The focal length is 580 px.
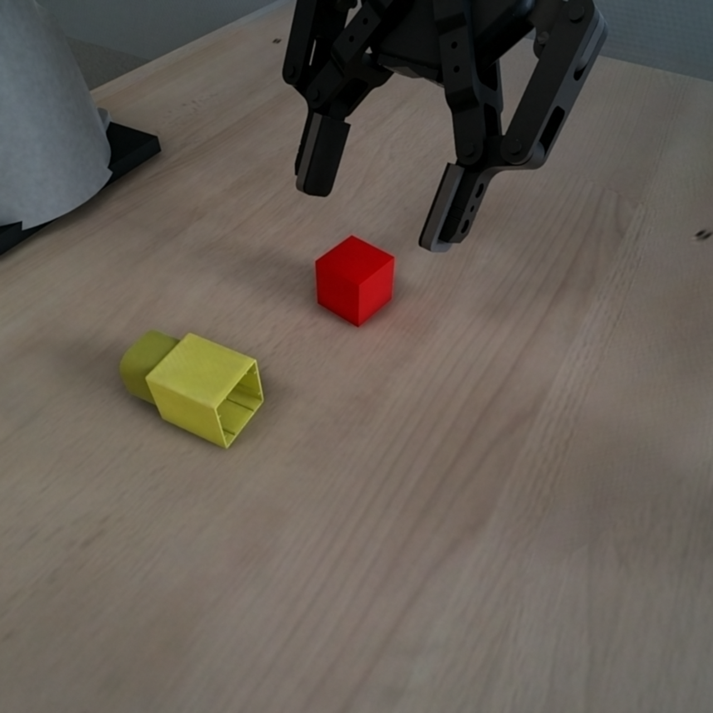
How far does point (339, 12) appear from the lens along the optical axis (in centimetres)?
27.6

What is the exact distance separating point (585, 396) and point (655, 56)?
18.25 inches

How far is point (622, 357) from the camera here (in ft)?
0.975

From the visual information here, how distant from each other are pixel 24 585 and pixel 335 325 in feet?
0.590

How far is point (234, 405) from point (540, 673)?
0.545 ft

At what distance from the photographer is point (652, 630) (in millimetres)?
209

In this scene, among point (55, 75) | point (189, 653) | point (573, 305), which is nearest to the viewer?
point (189, 653)

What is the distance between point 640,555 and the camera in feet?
0.746

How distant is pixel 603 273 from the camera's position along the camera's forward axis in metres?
0.342

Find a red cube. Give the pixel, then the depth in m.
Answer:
[346,277], 0.292 m

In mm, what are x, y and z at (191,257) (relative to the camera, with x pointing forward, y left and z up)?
(349, 100, 60)

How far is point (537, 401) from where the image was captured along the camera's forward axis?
278 mm

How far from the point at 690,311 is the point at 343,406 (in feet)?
0.667

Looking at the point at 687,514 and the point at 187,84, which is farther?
the point at 187,84

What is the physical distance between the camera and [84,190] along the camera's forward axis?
1.217ft

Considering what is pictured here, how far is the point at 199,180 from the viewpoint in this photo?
0.406 m

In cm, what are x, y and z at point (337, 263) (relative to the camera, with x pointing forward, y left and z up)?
(29.9, 1.0, 4.8)

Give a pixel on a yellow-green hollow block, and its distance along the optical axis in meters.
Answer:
(201, 391), 0.241 meters

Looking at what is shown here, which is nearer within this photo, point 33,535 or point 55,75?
point 33,535
